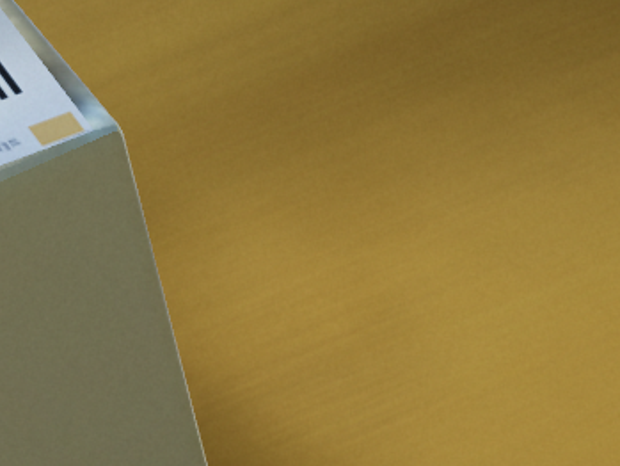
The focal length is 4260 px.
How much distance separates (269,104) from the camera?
0.77 m

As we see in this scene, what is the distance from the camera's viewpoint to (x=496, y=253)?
2.404 feet

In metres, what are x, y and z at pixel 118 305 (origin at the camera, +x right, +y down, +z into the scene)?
(-0.026, 0.010, 0.568)

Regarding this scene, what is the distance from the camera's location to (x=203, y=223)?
2.463ft

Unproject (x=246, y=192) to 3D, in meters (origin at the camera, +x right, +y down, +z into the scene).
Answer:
(-0.011, -0.007, 0.755)

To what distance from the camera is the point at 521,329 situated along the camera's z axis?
71.7cm

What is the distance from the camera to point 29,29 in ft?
1.88

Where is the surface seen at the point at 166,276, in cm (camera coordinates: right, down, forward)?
(-2.5, 0.8, 74.1)

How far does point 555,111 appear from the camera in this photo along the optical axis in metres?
0.76

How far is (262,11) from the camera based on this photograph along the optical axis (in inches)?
31.30

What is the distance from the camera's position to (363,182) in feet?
2.47

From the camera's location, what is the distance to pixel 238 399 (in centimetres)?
71.5
